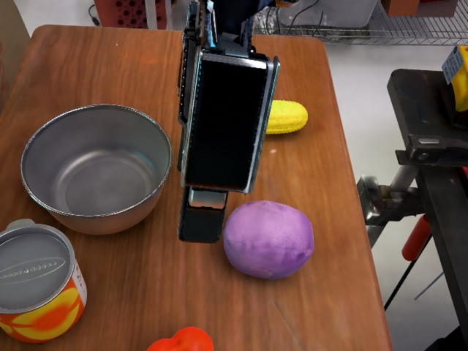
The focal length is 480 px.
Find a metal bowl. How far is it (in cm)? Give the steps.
Pixel: (97, 180)
Edges: (33, 133), (159, 196)
Apparent size = √((159 - 33)² + (196 - 133)²) = 141 px
Real size ≈ 11.8 cm
Distance from the camera = focal length · real size / apparent size = 480 · 11.8 / 141 = 40.2 cm
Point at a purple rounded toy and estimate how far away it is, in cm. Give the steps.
Pixel: (264, 233)
Edges: (223, 239), (313, 239)
Apparent size = 313 - 223 = 90 px
Real size ≈ 6.7 cm
Distance from the camera = focal length · real size / apparent size = 480 · 6.7 / 90 = 35.7 cm
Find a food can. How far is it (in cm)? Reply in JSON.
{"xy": [29, 330], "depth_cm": 32.3}
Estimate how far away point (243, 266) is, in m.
0.359
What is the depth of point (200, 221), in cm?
24.2
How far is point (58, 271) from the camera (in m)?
0.324
